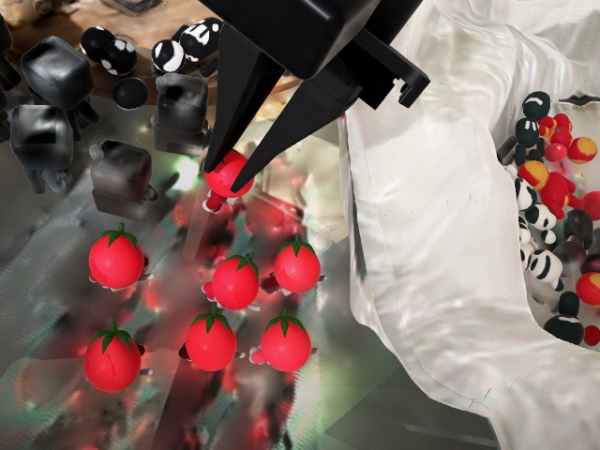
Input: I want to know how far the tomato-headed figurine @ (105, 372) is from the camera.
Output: About 20.9 centimeters
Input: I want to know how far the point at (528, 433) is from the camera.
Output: About 21.5 centimeters
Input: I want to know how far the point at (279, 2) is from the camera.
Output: About 11.5 centimeters
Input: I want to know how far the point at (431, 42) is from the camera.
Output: About 35.6 centimeters
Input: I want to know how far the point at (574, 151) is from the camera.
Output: About 38.0 centimeters
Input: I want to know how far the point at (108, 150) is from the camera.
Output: About 23.3 centimeters
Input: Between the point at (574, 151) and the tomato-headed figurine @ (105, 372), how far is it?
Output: About 37.1 centimeters
